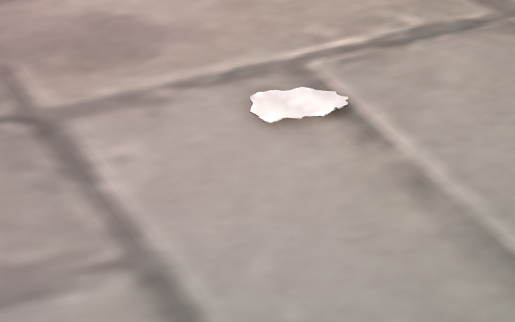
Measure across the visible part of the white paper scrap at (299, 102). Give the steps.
Actual span ≈ 3.5 cm
Edge pixels: (251, 108), (348, 98)
Span in pixels = √((348 - 251)² + (108 - 98)²) = 98 px
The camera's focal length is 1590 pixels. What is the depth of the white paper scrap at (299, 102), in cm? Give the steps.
Distance = focal length × actual span / span in pixels = 1590 × 3.5 / 98 = 56.8 cm
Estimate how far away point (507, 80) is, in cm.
57.5
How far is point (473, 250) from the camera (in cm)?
47.8
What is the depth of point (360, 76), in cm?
57.8
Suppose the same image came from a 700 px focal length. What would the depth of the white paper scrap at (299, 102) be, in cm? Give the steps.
Distance = focal length × actual span / span in pixels = 700 × 3.5 / 98 = 25.0 cm
